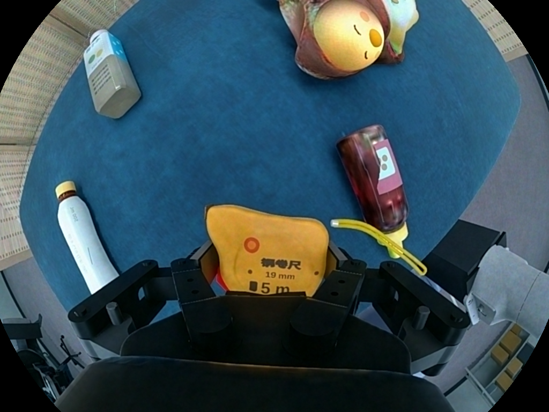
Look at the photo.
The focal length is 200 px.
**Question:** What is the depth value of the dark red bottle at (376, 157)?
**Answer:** About 7.1in.

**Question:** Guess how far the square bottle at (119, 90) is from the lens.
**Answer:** About 7.1in.

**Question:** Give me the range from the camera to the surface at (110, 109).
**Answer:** About 7.9in.

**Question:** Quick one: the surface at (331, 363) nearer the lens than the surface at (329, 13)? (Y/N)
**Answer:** Y.

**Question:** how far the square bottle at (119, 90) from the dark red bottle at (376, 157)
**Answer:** About 12.5in.

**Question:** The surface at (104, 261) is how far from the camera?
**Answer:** About 9.4in.

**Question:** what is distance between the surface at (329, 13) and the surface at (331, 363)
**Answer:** About 8.9in.

